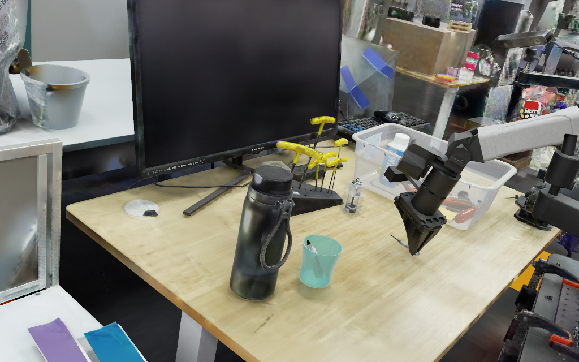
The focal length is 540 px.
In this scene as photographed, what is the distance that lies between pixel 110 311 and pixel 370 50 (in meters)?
1.552

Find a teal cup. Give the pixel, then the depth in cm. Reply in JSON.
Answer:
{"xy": [313, 271], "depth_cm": 100.8}

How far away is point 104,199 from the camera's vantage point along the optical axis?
118.6cm

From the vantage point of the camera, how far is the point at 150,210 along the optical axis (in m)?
1.170

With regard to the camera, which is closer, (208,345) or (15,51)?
(208,345)

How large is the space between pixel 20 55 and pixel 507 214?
1455 mm

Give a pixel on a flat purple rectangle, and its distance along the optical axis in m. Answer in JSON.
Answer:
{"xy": [51, 347], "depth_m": 0.859}

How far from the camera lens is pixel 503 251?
131.7 centimetres

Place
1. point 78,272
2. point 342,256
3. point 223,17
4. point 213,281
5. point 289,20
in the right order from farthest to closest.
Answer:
point 78,272
point 289,20
point 223,17
point 342,256
point 213,281

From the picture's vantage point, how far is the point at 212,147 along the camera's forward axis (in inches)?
50.63

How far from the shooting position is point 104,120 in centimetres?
162.8

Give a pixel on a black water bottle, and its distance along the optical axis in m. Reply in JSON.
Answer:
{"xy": [262, 263], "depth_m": 0.899}

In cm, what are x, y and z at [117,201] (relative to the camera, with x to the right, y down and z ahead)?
(-37.8, 4.4, 118.9)

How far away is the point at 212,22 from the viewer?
1211 millimetres

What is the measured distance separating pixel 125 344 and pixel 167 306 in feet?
4.134

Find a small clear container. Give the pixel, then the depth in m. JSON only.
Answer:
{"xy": [355, 192], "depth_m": 1.317}

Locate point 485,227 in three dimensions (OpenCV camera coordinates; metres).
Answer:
(0.516, 0.123, 1.427)

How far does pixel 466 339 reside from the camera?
7.507ft

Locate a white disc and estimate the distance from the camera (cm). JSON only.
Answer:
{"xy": [149, 210], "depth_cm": 117.0}

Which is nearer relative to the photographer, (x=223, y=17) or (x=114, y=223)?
(x=114, y=223)

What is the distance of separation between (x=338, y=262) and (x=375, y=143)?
568 mm

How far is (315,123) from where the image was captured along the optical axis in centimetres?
125.6
